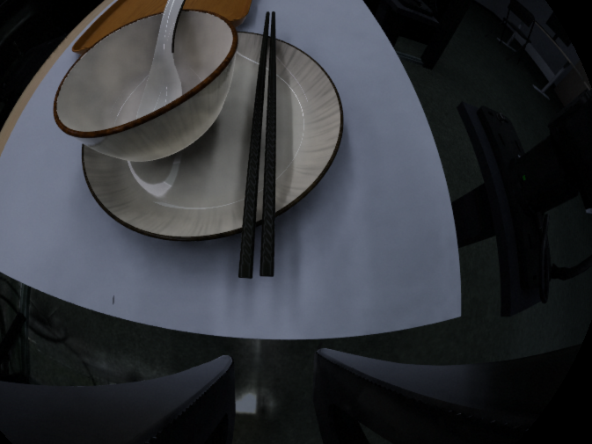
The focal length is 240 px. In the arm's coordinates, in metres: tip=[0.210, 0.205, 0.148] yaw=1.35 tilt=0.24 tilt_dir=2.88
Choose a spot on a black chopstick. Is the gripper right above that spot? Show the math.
Black chopstick: at (269, 212)
Going straight down, the gripper lands at: (267, 330)
Error right in the picture ≈ 0.000 m
Error up in the picture ≈ 0.059 m
Picture right, in the arm's axes = (cos(yaw), sin(yaw)) = (cos(1.35), sin(1.35)) = (0.219, 0.976)
Picture up, in the arm's axes = (-sin(yaw), cos(yaw)) = (-0.976, 0.219)
Move = error right * picture right + error up * picture up = 0.000 * (0.219, 0.976) + 0.059 * (-0.976, 0.219) = (-0.058, 0.013) m
New position = tip + move = (0.210, 0.205) + (-0.058, 0.013) = (0.152, 0.218) m
Distance to move = sqrt((-0.058)^2 + 0.013^2) = 0.059 m
Lined up (within 0.02 m)? 0.059 >= 0.02, so no
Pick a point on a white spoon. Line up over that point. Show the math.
White spoon: at (170, 89)
Going straight down, the gripper lands at: (267, 330)
Error right in the picture ≈ -0.070 m
Error up in the picture ≈ 0.153 m
Picture right, in the arm's axes = (cos(yaw), sin(yaw)) = (cos(1.35), sin(1.35)) = (0.219, 0.976)
Picture up, in the arm's axes = (-sin(yaw), cos(yaw)) = (-0.976, 0.219)
Move = error right * picture right + error up * picture up = -0.070 * (0.219, 0.976) + 0.153 * (-0.976, 0.219) = (-0.165, -0.035) m
New position = tip + move = (0.210, 0.205) + (-0.165, -0.035) = (0.045, 0.170) m
Distance to move = sqrt((-0.165)^2 + (-0.035)^2) = 0.169 m
Lined up to begin with (within 0.02 m)? 0.169 >= 0.02, so no
